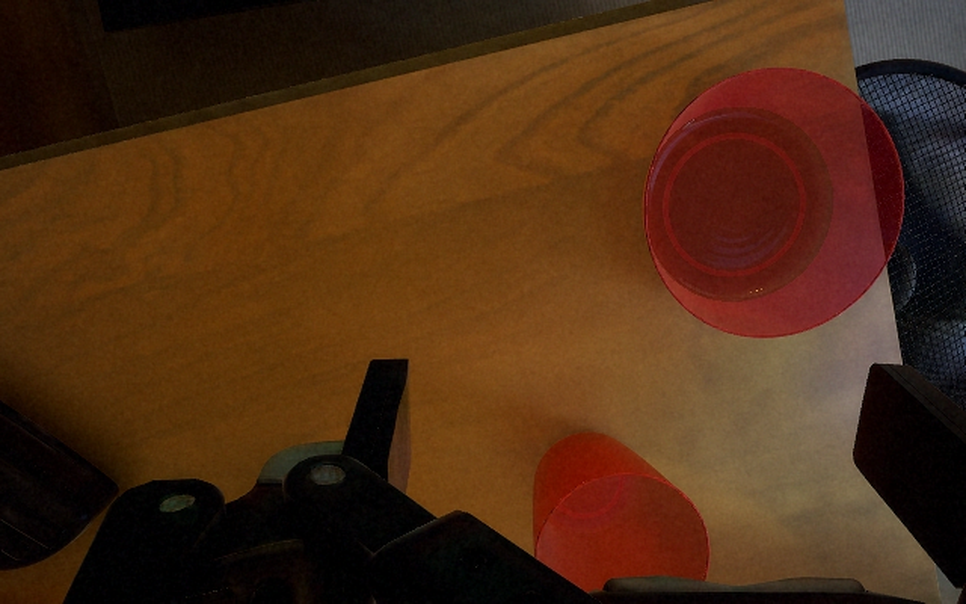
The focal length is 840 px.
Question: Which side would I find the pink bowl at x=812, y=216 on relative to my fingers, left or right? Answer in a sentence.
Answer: Pretty sure it's right.

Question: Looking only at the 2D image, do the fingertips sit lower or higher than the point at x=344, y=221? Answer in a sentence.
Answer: In the 2D image, the fingertips appear lower than the point at x=344, y=221.

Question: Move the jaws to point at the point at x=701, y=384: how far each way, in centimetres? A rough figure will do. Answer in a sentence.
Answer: Shift 9 cm to the right and 12 cm down.

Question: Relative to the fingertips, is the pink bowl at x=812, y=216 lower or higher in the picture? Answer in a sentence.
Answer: In the picture, the pink bowl at x=812, y=216 appears higher than the fingertips.

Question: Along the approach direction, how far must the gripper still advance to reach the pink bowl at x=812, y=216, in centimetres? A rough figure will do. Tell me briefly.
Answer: Looks like 25 cm.

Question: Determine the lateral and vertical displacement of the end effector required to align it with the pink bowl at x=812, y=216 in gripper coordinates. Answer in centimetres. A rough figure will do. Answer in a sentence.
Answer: To center the pink bowl at x=812, y=216 on the tool axis, the gripper moves 14 cm to the right and 3 cm down.

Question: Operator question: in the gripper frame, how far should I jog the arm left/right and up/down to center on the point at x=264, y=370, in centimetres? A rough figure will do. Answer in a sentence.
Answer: To line the gripper up with the point at x=264, y=370 in its own frame, it should move 13 cm to the left and 10 cm down.

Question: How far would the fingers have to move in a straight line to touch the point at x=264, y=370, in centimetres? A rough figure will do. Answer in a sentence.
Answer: Distance is 28 cm.

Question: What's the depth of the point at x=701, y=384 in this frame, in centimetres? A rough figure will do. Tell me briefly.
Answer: About 43 cm.

